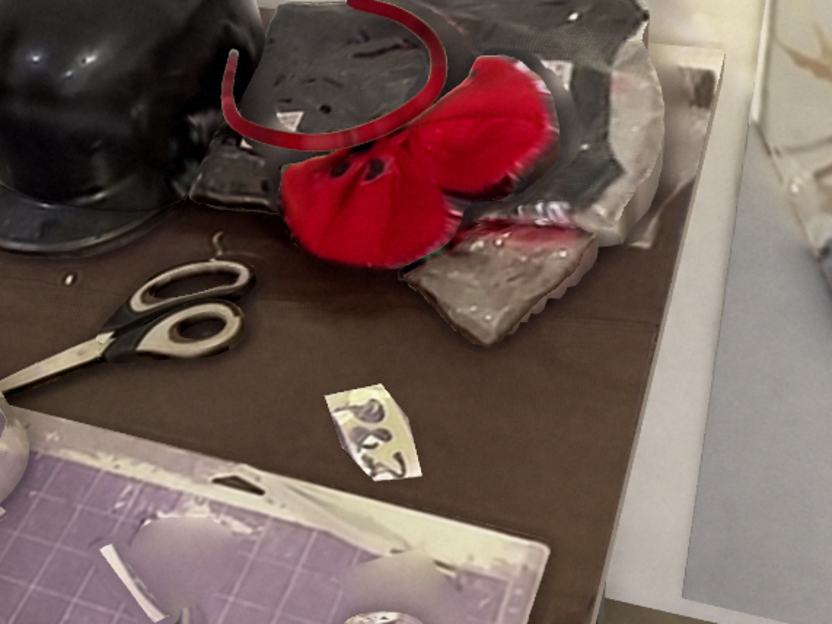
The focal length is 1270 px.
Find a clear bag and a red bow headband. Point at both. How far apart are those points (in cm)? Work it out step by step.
Clear bag: at (520, 264), depth ≈ 71.4 cm
Red bow headband: at (430, 159), depth ≈ 72.3 cm
Offset in the image plane ≈ 7.9 cm
Depth offset = 72.3 - 71.4 = 0.9 cm
Total distance = √(offset in the image plane² + depth offset²) = √(7.9² + 0.9²) = 8.0 cm
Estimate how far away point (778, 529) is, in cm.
122.9
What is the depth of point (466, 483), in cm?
64.4
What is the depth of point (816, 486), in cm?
115.8
